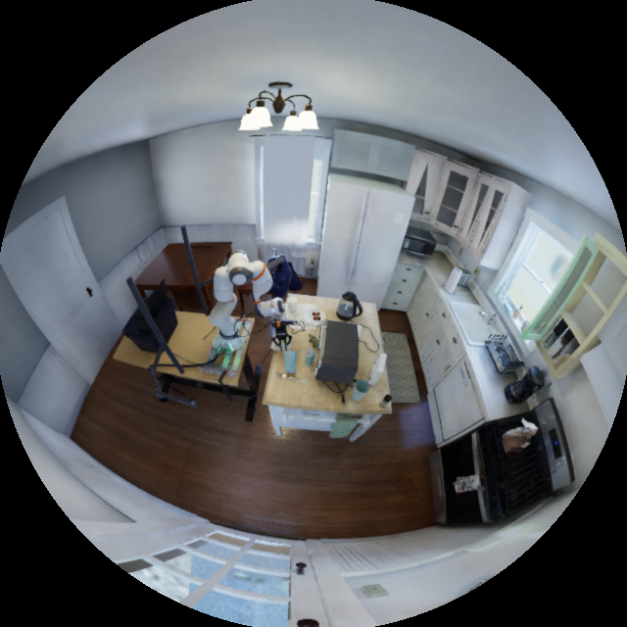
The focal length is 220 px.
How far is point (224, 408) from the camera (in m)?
1.981
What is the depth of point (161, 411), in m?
1.800
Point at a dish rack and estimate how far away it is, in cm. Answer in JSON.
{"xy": [493, 352], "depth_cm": 148.5}
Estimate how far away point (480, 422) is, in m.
1.236
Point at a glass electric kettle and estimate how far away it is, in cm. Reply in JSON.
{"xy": [346, 308], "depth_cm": 164.9}
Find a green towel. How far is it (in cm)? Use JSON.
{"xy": [345, 423], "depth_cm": 124.2}
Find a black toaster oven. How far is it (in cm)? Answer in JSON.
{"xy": [338, 355], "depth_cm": 125.2}
